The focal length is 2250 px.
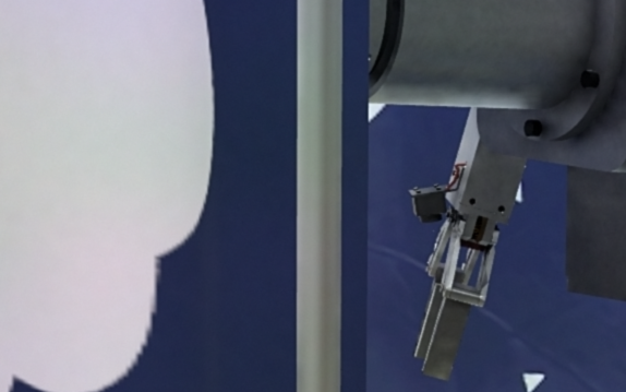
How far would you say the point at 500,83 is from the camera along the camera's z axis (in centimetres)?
123.0

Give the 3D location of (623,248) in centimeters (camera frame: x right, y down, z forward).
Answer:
(19.0, 3.2, 137.6)

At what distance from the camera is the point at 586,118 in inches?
49.16

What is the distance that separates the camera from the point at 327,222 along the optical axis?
0.889 m

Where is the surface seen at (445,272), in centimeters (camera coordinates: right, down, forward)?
(10.1, 5.8, 171.7)

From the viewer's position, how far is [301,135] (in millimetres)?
888

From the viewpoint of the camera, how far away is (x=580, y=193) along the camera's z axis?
1397mm

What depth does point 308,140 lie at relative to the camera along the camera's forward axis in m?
0.886

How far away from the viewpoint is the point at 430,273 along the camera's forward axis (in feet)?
5.864

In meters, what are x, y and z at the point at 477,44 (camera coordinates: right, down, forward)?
(0.088, -0.081, 1.206)

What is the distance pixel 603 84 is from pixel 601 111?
0.020 meters

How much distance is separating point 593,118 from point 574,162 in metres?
0.032

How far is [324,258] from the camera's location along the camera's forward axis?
891mm

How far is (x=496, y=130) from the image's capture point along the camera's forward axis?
4.404 ft
